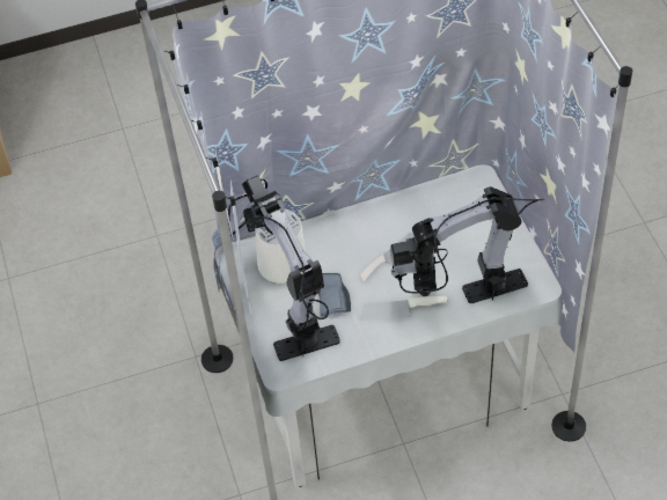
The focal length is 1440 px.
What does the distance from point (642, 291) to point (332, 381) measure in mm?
1534

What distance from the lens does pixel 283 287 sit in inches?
179.69

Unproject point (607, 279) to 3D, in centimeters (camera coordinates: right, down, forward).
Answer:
(102.8, 11.1, 542.0)

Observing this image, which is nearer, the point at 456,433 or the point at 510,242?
the point at 510,242

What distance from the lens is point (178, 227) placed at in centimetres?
567.2

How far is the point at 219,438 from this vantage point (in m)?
5.094

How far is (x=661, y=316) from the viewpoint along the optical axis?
5.309m

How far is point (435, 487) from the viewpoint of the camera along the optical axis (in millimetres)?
4937

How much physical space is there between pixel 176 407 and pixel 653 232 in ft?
6.364

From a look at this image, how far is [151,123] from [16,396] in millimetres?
1377

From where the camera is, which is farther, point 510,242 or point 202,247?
point 202,247

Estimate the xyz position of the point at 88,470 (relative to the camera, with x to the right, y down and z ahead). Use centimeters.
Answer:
(-86.3, 77.8, 504.2)

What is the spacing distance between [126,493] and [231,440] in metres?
0.409

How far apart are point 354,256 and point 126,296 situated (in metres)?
1.226

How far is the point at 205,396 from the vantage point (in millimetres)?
5200

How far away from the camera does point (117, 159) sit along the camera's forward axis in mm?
5902

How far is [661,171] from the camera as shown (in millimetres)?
5716

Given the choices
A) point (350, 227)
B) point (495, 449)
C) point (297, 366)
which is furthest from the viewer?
point (495, 449)

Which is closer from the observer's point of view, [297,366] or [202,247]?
[297,366]

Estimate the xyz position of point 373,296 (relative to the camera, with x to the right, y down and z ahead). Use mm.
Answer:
(126, 148, 4525)

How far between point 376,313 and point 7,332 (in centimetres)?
165.9

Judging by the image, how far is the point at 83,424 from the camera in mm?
5156

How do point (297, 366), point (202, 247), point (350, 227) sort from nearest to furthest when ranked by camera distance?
point (297, 366), point (350, 227), point (202, 247)
